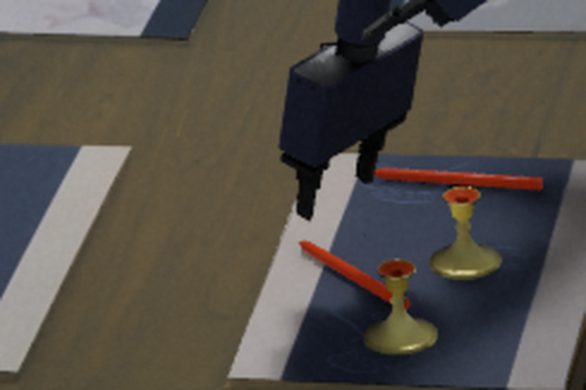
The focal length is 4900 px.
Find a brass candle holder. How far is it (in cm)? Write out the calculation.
Position in the image: (395, 278)
Edge pixels: (400, 261), (400, 353)
Span in pixels = 353 - 261 = 92 px
Physical span ≈ 8.3 cm
Depth = focal length × physical span / span in pixels = 4900 × 8.3 / 92 = 442.1 cm
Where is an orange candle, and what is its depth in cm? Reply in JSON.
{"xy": [484, 178], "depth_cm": 465.8}
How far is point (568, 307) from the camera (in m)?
4.441
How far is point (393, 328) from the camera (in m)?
4.398
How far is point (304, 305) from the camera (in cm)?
448.4
